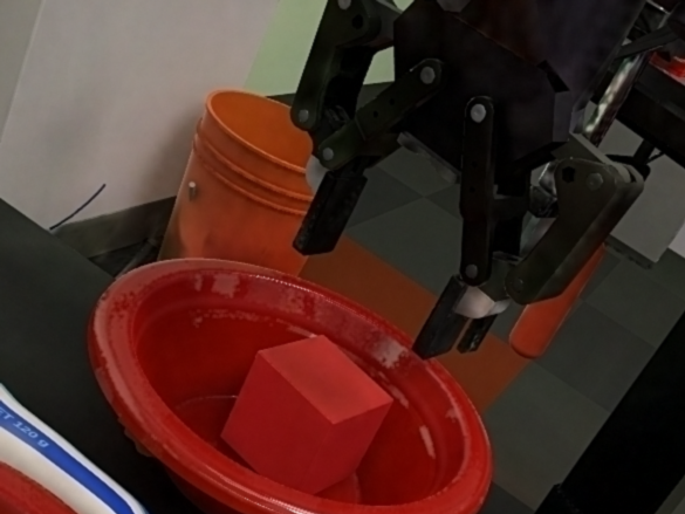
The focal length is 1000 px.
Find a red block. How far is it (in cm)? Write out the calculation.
Position in the image: (280, 416)
Endpoints: (244, 379), (368, 447)
Size in pixels = sqrt((368 - 244)^2 + (447 - 379)^2) = 141 px
True size: about 6.4 cm
Distance from the camera = focal length * true size / size in pixels = 1000 * 6.4 / 141 = 45.4 cm
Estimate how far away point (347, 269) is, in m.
2.393
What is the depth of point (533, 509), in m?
1.911
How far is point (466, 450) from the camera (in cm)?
42.6
